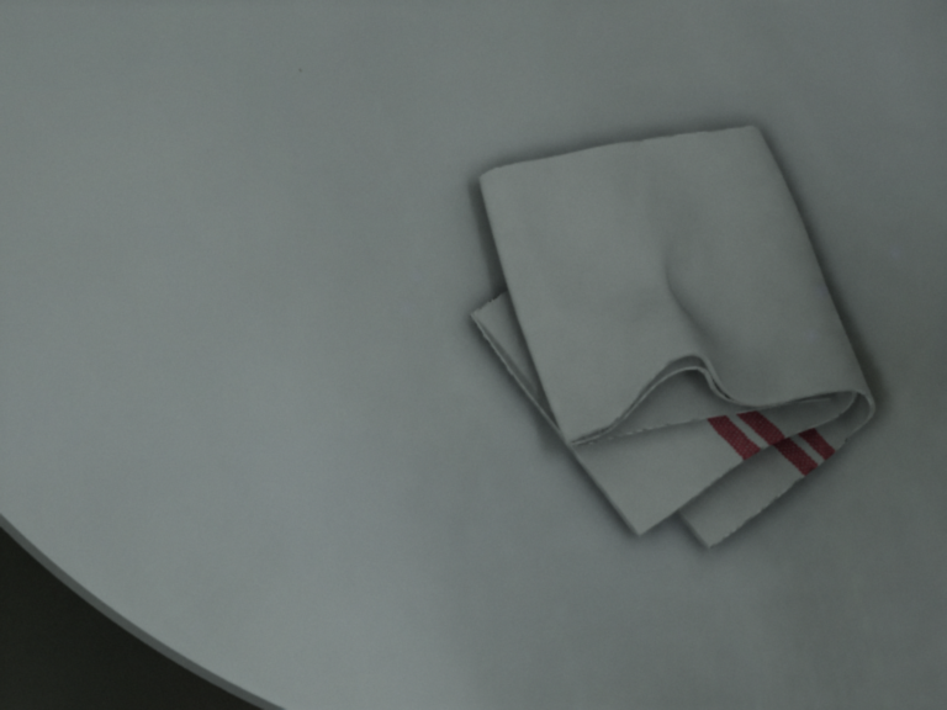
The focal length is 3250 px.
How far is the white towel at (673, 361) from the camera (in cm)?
160.1
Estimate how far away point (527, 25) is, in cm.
164.4
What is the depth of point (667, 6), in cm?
166.2
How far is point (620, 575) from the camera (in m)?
1.588
